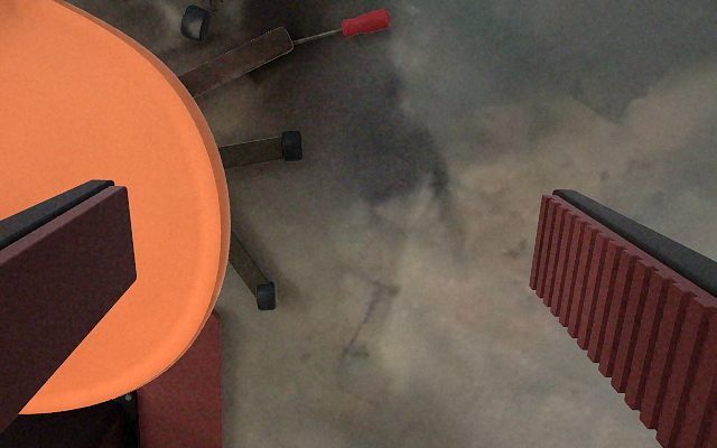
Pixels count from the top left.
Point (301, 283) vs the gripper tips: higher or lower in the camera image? lower
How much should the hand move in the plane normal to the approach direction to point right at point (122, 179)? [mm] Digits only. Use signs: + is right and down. (-149, 46)
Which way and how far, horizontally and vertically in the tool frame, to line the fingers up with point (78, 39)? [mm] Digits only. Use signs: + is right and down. (-172, -46)
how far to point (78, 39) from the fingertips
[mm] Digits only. 314
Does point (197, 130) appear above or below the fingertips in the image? above
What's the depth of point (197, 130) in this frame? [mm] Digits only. 366
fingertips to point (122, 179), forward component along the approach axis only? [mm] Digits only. 240
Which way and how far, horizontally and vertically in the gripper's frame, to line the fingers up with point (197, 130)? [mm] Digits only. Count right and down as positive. (-97, 14)
